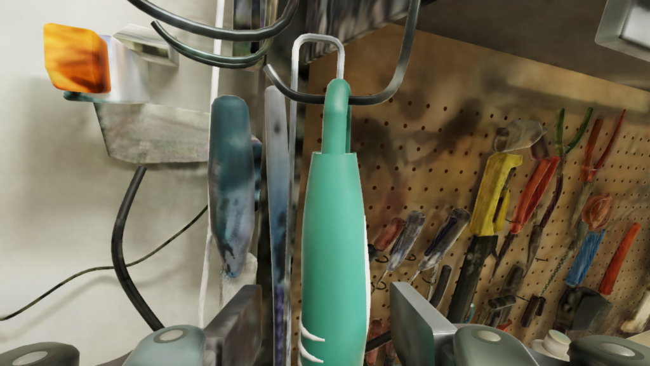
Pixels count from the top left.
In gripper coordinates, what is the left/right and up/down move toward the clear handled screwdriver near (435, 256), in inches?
You'd move 4.7 in to the right and 0.8 in down.
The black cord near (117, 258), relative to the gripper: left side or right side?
Left, that's it.
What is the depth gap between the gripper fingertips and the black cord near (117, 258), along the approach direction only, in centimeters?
7.5 cm along the approach axis.
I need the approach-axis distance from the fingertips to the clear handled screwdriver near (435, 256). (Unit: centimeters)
19.5 cm ahead.
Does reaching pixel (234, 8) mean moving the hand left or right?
Left, that's it.
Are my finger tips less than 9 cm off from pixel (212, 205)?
Yes.
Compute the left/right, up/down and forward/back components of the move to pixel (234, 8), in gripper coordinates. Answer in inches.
The TCP reaches pixel (234, 8) after a tool-frame translation of 2.6 in to the left, 7.0 in up and 3.4 in forward.
